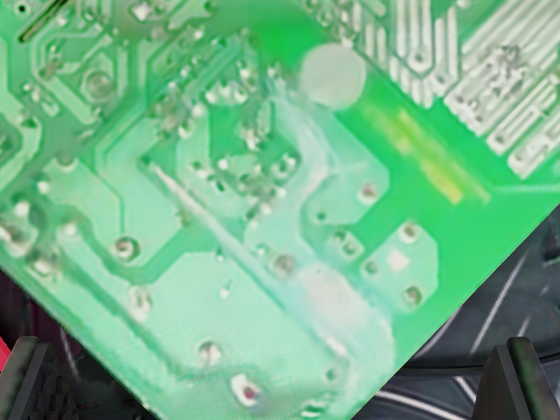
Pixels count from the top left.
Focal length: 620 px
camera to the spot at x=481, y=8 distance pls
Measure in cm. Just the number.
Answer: 11
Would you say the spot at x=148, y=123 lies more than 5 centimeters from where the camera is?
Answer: yes
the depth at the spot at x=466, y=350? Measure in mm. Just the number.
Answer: 154
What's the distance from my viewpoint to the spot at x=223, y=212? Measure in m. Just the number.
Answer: 0.11
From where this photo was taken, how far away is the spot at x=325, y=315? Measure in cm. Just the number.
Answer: 11
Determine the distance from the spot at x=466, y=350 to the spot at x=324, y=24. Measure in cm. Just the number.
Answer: 9
